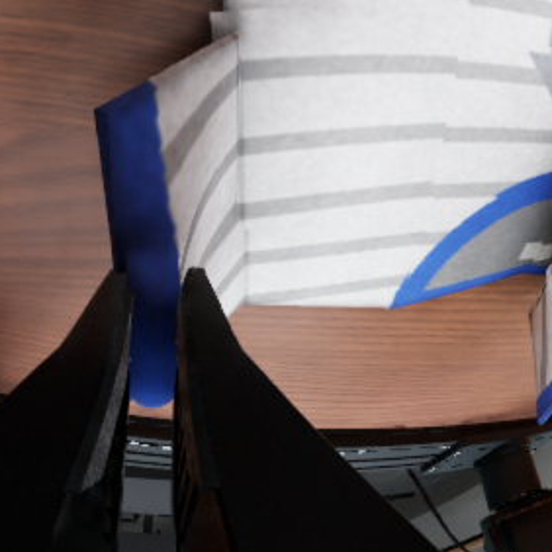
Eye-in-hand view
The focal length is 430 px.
Question: What distance is the spot at (327,100) from the camera at, in millimetres?
Answer: approx. 132 mm

Question: If I'm looking through this camera, how far away is the spot at (507,89), in millimetres?
Answer: approx. 143 mm

Question: So which is further, the spot at (247,188) or the spot at (484,347)?
Answer: the spot at (484,347)

